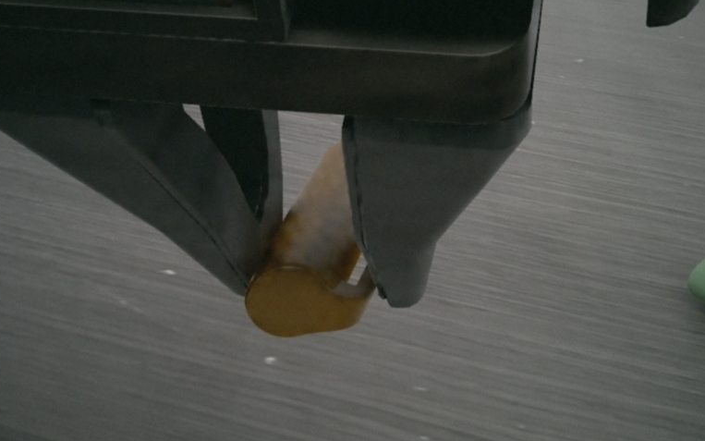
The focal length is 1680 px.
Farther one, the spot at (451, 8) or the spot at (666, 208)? The spot at (666, 208), by depth.
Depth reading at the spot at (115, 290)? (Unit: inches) Roughly 16.8 inches.
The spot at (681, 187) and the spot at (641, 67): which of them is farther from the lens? The spot at (641, 67) is the more distant one.
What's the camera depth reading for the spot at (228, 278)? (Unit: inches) That's 9.8 inches.
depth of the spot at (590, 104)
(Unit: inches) 22.4 inches or so.
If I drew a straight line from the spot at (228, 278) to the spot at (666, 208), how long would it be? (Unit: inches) Approximately 10.3 inches.
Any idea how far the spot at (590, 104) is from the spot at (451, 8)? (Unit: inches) Around 15.7 inches, point to point.
